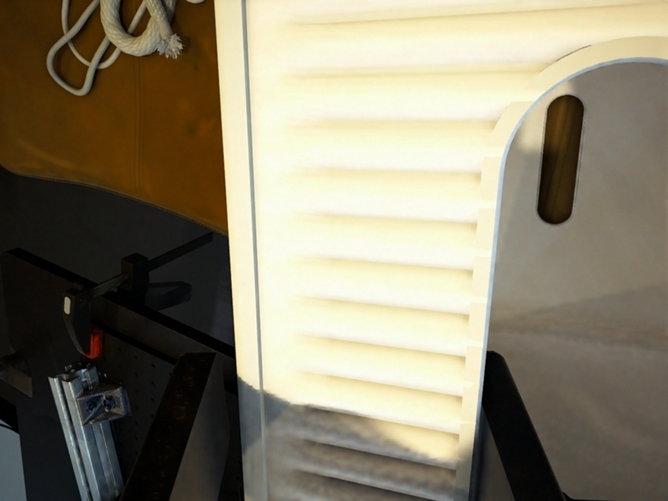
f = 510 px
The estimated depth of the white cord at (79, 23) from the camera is 555 mm.
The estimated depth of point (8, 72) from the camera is 609 mm.
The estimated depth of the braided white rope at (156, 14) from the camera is 489 mm.
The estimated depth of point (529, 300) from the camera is 432 mm.
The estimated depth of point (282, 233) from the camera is 74 mm.
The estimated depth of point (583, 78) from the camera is 374 mm.
